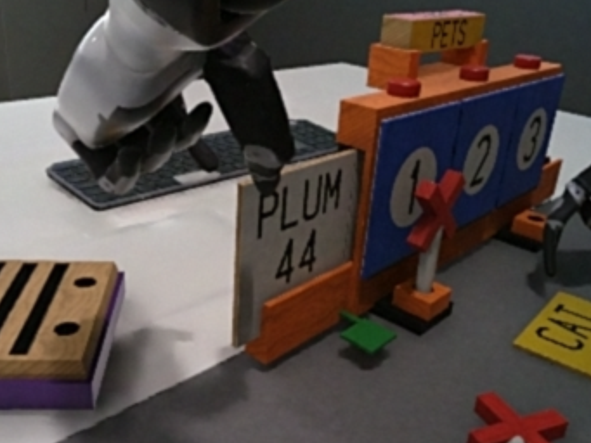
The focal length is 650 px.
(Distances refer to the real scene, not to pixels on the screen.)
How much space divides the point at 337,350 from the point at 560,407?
15.1 centimetres

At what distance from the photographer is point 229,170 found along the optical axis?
77.8 centimetres

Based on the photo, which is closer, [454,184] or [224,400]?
[224,400]

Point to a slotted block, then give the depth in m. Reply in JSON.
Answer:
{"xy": [18, 357], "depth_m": 0.374}

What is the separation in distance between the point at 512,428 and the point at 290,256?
0.555ft

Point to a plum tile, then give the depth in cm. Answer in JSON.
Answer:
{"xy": [274, 232], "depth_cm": 40.3}

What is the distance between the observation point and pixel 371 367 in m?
0.448

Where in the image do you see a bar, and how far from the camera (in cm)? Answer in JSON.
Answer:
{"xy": [435, 33], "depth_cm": 53.5}

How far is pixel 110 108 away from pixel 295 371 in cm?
24.9

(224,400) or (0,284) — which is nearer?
(224,400)

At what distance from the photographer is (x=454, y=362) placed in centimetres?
46.1

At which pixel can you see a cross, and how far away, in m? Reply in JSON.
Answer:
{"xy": [512, 436], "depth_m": 0.376}

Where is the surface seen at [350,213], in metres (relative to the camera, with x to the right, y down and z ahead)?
(0.039, -0.005, 0.463)

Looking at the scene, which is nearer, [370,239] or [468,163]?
[370,239]

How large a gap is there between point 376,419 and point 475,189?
25.4cm

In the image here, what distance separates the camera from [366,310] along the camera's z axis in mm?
502

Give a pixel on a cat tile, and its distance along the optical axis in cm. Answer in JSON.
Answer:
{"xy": [571, 329], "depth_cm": 50.5}

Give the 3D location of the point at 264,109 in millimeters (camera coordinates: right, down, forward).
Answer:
(-14, -49, 282)

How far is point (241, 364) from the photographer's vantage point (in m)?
0.440

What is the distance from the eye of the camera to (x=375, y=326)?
46.2cm

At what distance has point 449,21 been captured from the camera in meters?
0.545

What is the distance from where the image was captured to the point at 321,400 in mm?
412
